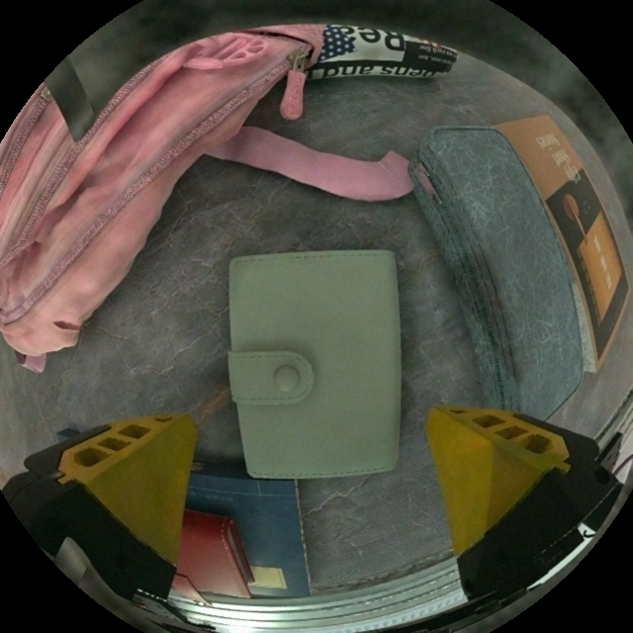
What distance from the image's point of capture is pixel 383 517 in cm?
11.3

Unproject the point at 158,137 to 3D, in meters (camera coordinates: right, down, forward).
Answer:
(-0.061, -0.069, 0.065)

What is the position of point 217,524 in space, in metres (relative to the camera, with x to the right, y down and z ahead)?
(-0.050, 0.104, 0.086)

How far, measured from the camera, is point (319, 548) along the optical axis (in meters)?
0.112

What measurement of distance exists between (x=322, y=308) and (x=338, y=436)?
56 mm

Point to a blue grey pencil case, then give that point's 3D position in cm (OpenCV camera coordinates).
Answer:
[497,225], at (7.6, -3.9, 8.1)

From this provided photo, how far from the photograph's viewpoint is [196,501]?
9.8 centimetres

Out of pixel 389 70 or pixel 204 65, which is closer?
pixel 204 65

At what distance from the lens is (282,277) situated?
10.0 centimetres

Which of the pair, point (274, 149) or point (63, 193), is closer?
point (63, 193)

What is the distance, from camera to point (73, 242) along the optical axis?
2.48 inches

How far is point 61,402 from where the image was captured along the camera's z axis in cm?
11.0

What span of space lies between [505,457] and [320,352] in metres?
0.077

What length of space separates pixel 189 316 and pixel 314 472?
9.6 centimetres

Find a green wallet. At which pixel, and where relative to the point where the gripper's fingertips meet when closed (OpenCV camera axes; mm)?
(297, 410), offset (-7, -4, 2)

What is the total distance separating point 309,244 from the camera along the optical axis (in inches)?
4.53

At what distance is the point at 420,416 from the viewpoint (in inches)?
4.52

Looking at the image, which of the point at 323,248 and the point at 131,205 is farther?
the point at 323,248

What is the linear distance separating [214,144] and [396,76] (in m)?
0.156
